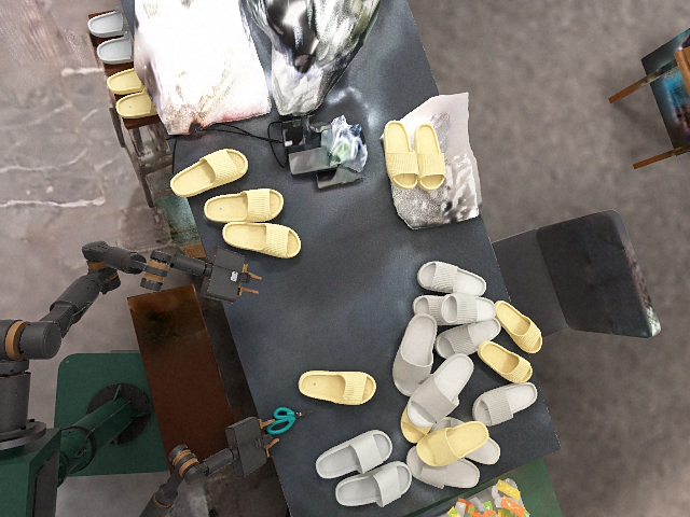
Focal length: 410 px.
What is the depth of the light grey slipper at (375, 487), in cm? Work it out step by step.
Physical size ≈ 25.4 cm
Opposite edges: (338, 501), (411, 475)
Size in pixels = sqrt((411 - 338)^2 + (501 - 475)^2) = 77 px
Depth = focal length * physical size / size in pixels = 410 * 25.4 / 77 = 135.2 cm
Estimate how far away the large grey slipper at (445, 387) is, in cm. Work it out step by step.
Physical size ≈ 28.3 cm
Opposite edges: (411, 422), (472, 362)
Size in pixels = sqrt((472 - 411)^2 + (422 - 362)^2) = 86 px
Depth = focal length * physical size / size in pixels = 410 * 28.3 / 86 = 134.9 cm
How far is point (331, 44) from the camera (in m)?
1.358
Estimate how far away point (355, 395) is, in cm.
132.9
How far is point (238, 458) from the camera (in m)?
1.190
